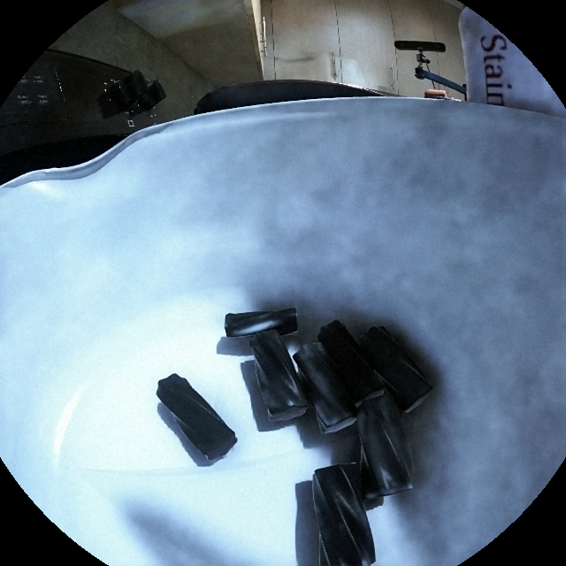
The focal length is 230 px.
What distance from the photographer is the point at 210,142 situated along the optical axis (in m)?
0.115

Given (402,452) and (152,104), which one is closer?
(402,452)

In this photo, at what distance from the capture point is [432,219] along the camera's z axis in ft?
0.254

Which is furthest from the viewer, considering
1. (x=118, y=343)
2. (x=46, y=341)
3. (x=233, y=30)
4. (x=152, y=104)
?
(x=233, y=30)

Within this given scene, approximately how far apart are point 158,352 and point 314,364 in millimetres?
96

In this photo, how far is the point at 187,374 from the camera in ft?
0.363

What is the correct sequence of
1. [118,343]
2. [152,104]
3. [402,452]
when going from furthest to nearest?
[152,104]
[118,343]
[402,452]

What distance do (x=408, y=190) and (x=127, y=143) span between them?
0.164 metres

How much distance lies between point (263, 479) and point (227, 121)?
182 millimetres

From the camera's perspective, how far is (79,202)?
94 millimetres

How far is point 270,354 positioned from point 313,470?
55 millimetres

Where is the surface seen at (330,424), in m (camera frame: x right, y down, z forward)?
(0.017, 0.051, 0.070)

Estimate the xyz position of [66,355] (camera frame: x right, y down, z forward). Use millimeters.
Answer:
(-129, 44, 88)

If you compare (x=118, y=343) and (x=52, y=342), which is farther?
(x=118, y=343)

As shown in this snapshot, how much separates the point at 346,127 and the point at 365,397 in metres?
0.123

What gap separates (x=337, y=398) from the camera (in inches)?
3.05

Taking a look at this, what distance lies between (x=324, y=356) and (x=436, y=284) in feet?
0.187

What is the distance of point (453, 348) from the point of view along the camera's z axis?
2.68 inches

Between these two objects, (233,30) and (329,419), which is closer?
(329,419)

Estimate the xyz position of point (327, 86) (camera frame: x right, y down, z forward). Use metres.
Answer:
(0.027, -0.117, 0.099)

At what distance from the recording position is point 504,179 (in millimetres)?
47

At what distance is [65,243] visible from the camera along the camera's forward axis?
0.091 metres

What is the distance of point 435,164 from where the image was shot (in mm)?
71
